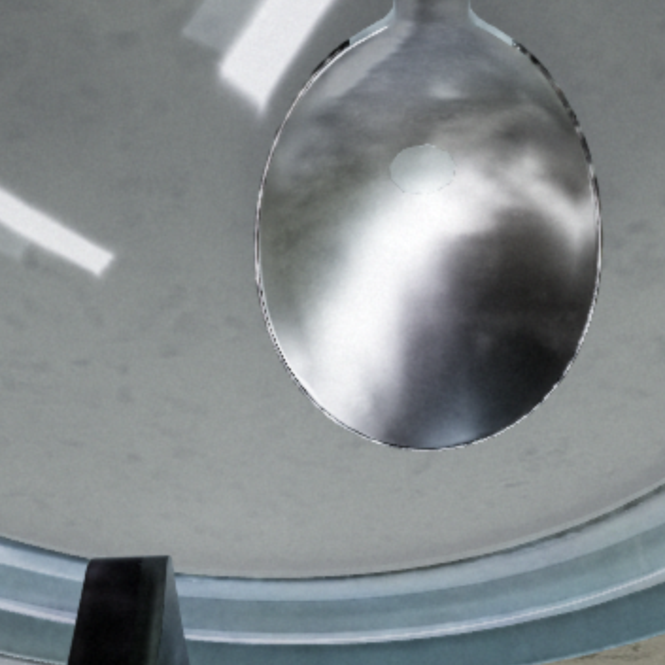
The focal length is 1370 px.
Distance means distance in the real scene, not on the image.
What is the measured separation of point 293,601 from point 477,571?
0.033m

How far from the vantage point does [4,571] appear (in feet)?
0.769

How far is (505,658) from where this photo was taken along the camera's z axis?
0.239 meters

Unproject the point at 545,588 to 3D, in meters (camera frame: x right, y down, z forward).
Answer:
(0.035, 0.042, 0.228)

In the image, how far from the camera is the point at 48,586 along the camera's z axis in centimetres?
23.7

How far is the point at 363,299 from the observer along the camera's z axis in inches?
6.56

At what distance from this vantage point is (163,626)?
0.119 metres

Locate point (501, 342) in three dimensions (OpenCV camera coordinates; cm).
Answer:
(2.1, 0.1, 16.8)

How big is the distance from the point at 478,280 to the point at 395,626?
0.093 meters

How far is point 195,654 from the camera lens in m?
0.249

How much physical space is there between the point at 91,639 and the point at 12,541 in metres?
0.119

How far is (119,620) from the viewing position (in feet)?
0.392

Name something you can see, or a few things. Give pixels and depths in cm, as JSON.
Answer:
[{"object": "silver spoon", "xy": [386, 329], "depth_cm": 16.9}]

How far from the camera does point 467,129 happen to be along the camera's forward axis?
14.8cm
